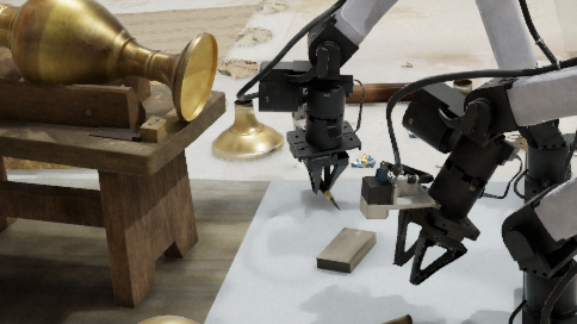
Along the camera's viewing axis, the large gold brass vase seen at x=56, y=32 is 1.53 m out.
The blue yellow wrapper seen at x=363, y=161 is more remote from the camera than the sharpening stone seen at x=347, y=250 by 0.31 m.
The range from the camera to the point at x=390, y=291 is 1.60 m.
Depth-wise, of the point at x=426, y=275 and the point at x=171, y=5, the nearer is the point at x=426, y=275.
From the viewpoint of this photo, the point at x=113, y=128 is 1.56 m away.
